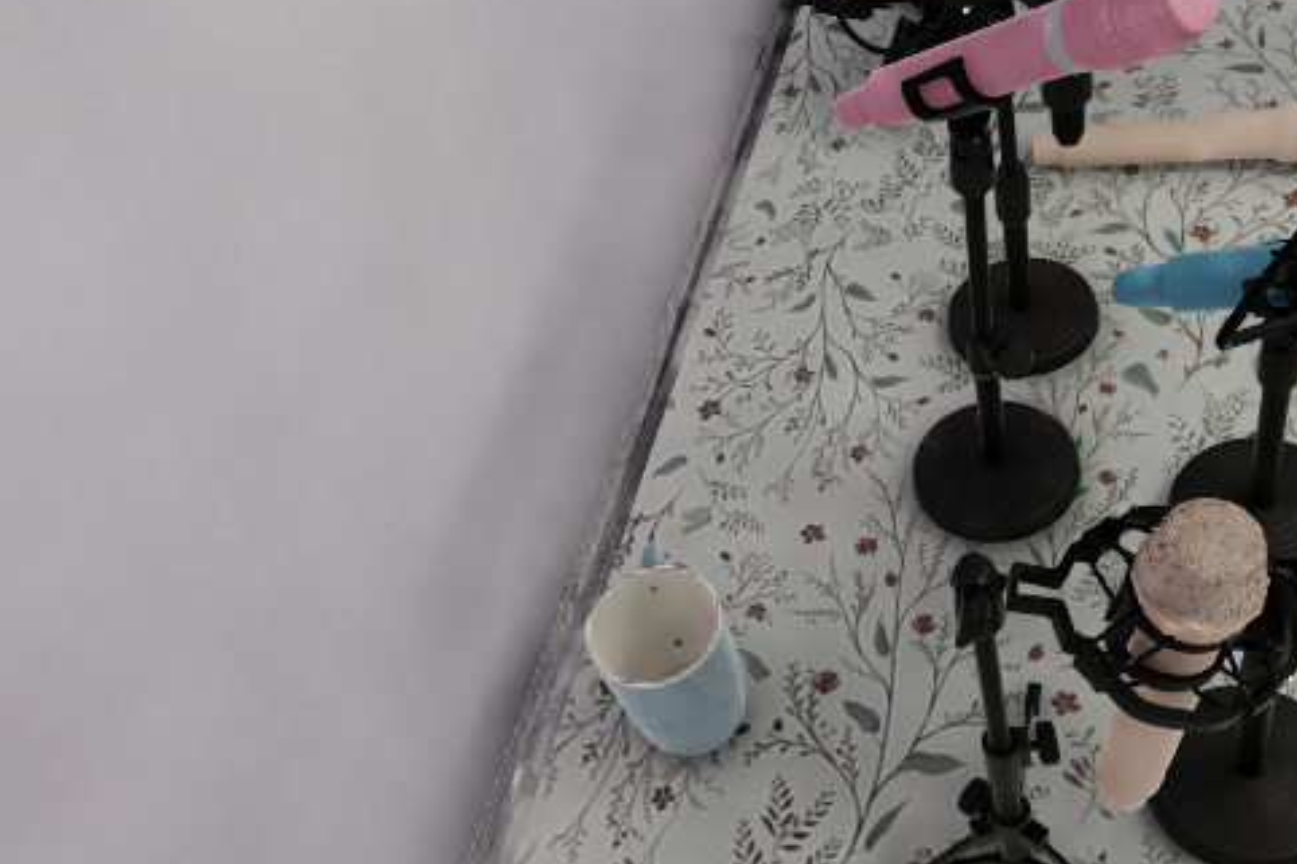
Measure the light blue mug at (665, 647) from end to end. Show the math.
Physical size ≈ 12.1 cm
Endpoints: (607, 589), (739, 722)
Size in pixels = sqrt((739 - 607)^2 + (722 - 589)^2) = 187 px
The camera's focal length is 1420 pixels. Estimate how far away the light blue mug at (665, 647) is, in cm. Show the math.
Distance from the camera = focal length * physical size / size in pixels = 1420 * 12.1 / 187 = 91.9 cm
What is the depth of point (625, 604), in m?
0.874
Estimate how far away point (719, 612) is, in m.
0.833
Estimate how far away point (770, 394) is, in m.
1.076
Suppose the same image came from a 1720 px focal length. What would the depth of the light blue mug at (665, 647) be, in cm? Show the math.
Distance from the camera = focal length * physical size / size in pixels = 1720 * 12.1 / 187 = 111.3 cm
